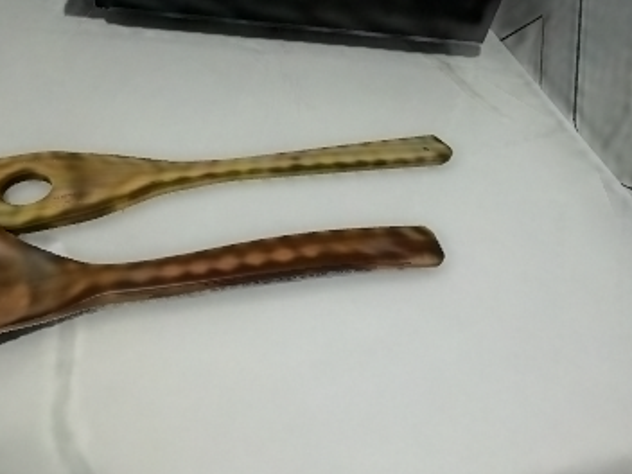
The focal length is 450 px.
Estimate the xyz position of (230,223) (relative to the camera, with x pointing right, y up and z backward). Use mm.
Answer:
(-46, 7, -248)

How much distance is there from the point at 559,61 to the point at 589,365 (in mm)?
294

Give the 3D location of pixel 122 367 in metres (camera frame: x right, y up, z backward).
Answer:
(-0.079, -0.053, -0.184)

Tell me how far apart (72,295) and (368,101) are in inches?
10.17

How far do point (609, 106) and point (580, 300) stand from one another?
0.606ft

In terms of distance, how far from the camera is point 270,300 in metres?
0.22

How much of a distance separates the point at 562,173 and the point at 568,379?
0.18m

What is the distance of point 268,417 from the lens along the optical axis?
0.18 metres

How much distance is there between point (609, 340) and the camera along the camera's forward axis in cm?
23.6

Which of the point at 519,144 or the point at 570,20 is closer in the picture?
the point at 519,144

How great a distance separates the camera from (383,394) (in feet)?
0.64

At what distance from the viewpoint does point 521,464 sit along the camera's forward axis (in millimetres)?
184

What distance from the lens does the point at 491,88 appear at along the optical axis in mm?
410

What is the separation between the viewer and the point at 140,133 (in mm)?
288

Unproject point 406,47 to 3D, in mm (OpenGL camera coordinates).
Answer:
(87, 181, -440)

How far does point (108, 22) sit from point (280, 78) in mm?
152

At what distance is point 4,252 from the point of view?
7.85 inches

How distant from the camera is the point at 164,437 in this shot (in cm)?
16.9

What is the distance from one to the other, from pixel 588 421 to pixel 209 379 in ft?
0.55
